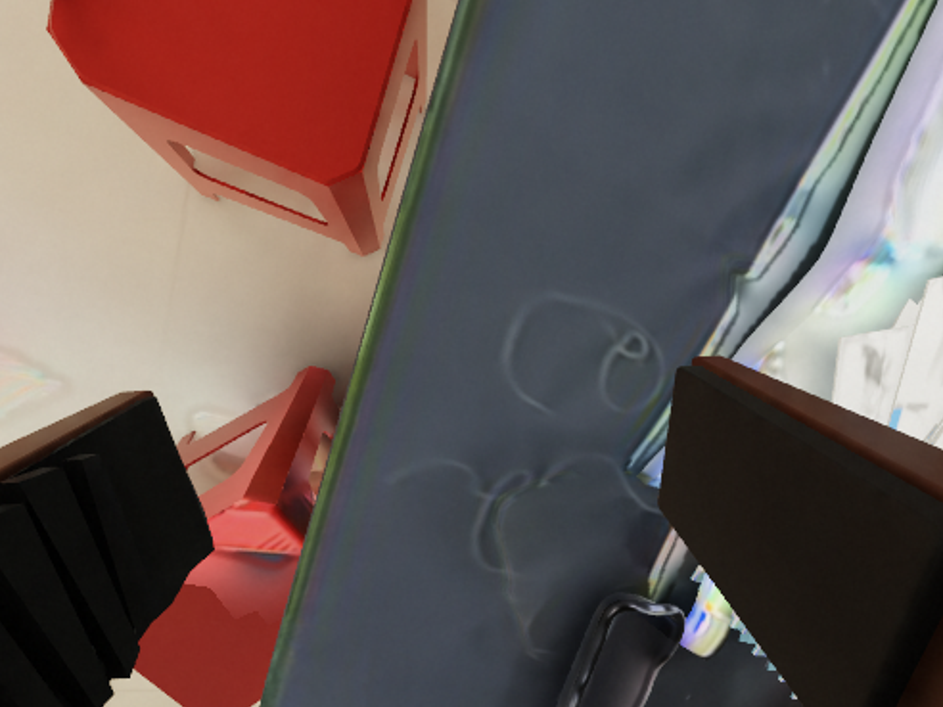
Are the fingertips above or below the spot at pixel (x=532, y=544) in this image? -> above
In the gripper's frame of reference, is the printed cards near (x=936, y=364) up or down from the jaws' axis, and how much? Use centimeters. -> down by 3.2
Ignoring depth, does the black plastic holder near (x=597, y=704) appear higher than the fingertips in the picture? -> no
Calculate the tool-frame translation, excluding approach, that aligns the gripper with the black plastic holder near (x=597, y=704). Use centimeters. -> right by 8.9 and down by 25.2
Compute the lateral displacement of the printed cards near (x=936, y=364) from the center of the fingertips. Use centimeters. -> right by 24.4
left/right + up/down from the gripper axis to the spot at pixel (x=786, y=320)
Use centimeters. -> right by 17.2 and down by 1.2
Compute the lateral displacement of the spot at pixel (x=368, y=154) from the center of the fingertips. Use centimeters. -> left by 8.0
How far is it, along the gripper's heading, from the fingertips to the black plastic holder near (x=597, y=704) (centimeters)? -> 11.1
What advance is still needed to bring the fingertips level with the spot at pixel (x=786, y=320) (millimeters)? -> 142
